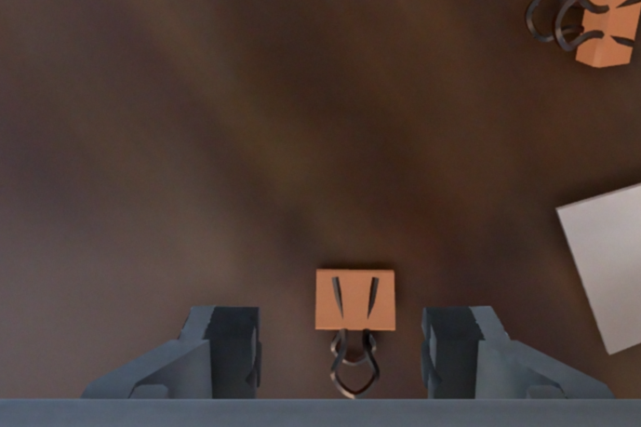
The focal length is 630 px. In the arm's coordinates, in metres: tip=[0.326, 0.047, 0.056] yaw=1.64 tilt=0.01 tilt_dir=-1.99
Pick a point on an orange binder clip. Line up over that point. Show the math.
Orange binder clip: at (363, 287)
Spot straight below the gripper: (340, 314)
Gap right in the picture ≈ 0.005 m
Gap up in the picture ≈ 0.005 m
Picture right, in the arm's axes = (cos(yaw), sin(yaw)) = (cos(1.64), sin(1.64)) = (-0.069, 0.998)
Picture up, in the arm's axes = (-sin(yaw), cos(yaw)) = (-0.998, -0.069)
Move = gap right * picture right + gap up * picture up = 0.005 * (-0.069, 0.998) + 0.005 * (-0.998, -0.069) = (-0.005, 0.005) m
Goal = tip + move = (0.326, 0.047) + (-0.005, 0.005) = (0.321, 0.052) m
Distance to move = sqrt((-0.005)^2 + 0.005^2) = 0.007 m
Lined up before the move (within 0.02 m)? 0.007 < 0.02, so yes
